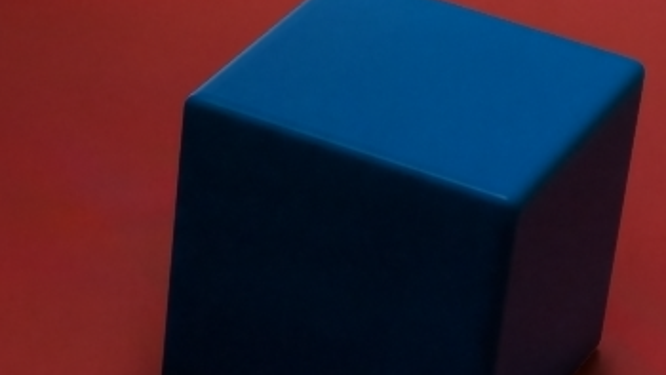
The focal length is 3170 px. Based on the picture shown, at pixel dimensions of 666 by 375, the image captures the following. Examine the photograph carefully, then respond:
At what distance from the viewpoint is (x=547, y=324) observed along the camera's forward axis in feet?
1.468

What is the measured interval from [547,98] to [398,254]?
0.110 feet

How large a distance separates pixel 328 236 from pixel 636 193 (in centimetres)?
10.4

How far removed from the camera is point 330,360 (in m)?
0.440

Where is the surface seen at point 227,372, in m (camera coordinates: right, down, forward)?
(-0.015, 0.026, 0.449)

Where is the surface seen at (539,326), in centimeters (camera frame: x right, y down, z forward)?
(2.9, 1.9, 44.4)

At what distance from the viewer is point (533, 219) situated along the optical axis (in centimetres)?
42.6

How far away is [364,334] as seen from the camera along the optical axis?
0.435 meters

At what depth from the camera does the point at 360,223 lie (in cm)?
42.8

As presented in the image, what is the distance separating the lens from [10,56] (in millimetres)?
542

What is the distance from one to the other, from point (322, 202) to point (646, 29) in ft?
0.522

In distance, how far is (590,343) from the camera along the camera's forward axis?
1.551ft

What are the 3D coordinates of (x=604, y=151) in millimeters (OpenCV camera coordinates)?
(38, -5, 447)

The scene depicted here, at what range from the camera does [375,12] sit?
460mm

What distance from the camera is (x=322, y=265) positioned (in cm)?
43.4

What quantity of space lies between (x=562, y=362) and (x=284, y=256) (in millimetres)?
50
